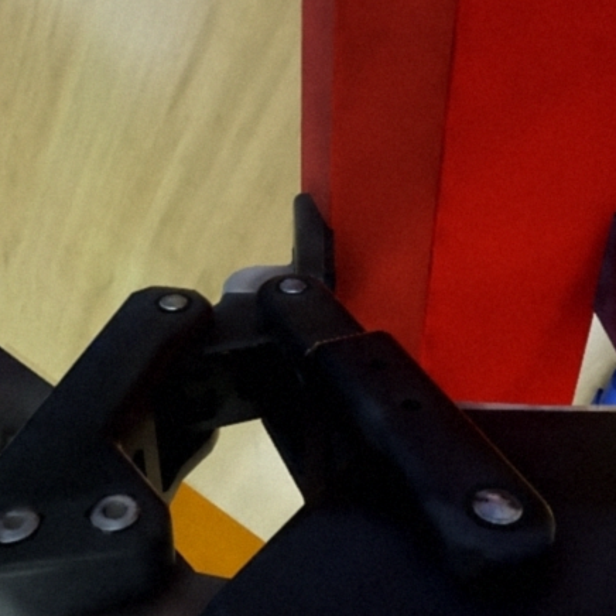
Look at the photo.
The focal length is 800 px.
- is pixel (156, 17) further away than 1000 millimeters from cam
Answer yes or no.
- No.
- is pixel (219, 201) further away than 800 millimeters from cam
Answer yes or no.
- No.
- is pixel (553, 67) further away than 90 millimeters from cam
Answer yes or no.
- Yes.
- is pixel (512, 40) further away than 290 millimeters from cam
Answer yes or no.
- No.
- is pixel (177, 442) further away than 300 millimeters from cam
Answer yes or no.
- No.
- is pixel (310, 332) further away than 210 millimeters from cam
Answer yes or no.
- No.
